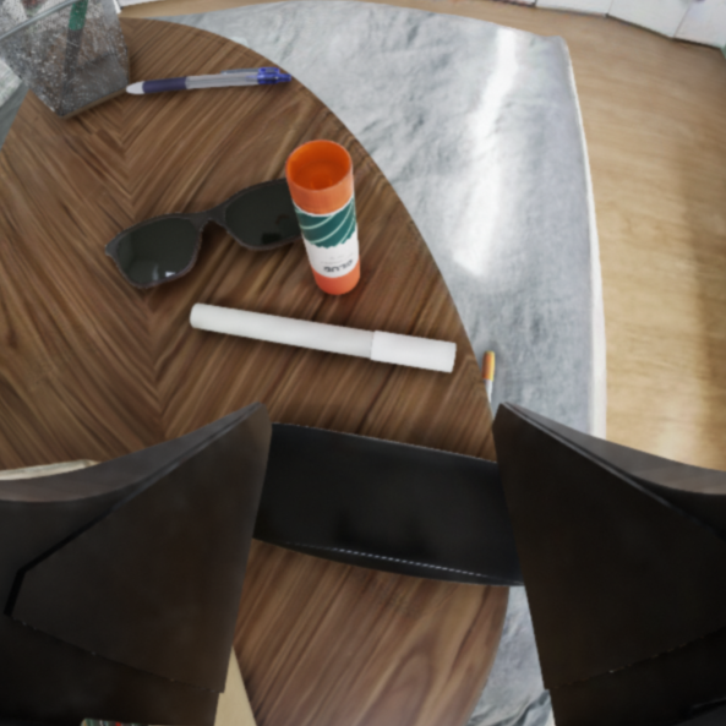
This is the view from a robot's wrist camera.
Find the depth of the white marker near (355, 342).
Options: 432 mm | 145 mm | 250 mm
250 mm

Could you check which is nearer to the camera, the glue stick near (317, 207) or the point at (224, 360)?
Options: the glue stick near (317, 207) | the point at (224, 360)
the glue stick near (317, 207)

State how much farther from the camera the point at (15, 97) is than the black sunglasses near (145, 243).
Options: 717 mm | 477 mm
717 mm

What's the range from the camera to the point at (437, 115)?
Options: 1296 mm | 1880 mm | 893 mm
893 mm

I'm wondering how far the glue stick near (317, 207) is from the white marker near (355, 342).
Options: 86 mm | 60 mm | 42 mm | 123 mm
86 mm

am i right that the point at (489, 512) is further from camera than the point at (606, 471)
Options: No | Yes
Yes

